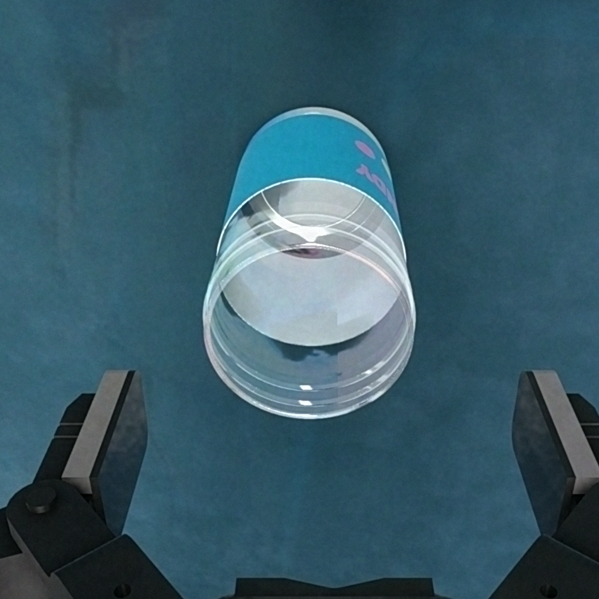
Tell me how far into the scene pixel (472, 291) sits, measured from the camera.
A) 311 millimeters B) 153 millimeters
A) 311 millimeters
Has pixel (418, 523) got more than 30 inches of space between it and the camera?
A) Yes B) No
B) No
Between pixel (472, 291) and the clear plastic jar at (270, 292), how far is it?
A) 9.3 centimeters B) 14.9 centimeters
A) 9.3 centimeters
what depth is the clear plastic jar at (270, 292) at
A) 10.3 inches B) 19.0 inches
A) 10.3 inches
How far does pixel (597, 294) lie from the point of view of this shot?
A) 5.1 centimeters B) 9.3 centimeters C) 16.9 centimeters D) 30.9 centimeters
D) 30.9 centimeters
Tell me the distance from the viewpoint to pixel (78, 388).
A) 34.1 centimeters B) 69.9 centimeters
A) 34.1 centimeters
